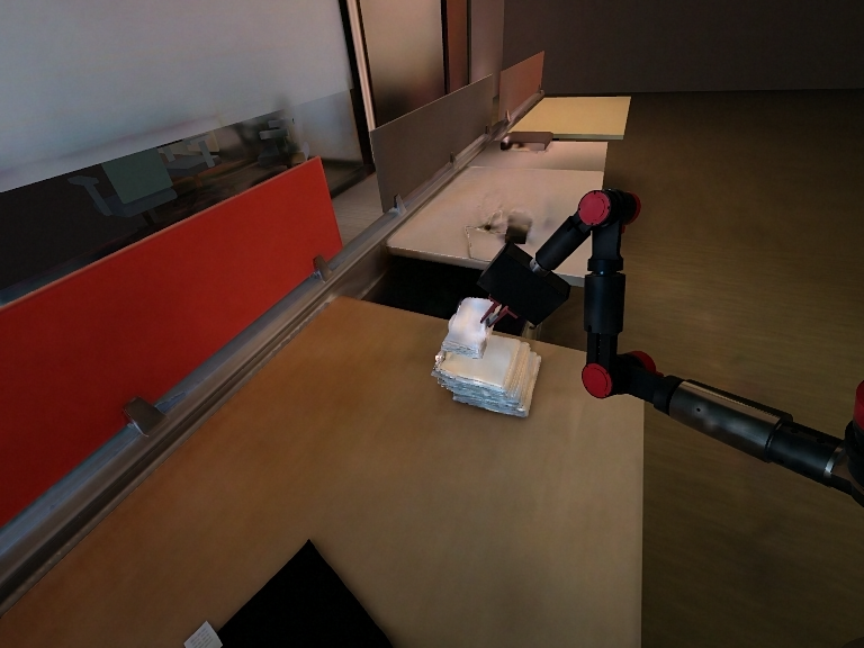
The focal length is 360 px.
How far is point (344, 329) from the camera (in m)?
1.064
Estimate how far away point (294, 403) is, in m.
0.864
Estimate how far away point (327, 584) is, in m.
0.571
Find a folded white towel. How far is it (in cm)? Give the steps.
Position in the image: (464, 327)
Opposite edges: (449, 328), (487, 343)
Span in the image = sqrt((487 - 449)**2 + (343 - 328)**2) = 41 px
Real span ~ 8.8 cm
Depth = focal length * real span / span in the image = 360 * 8.8 / 41 = 77.3 cm
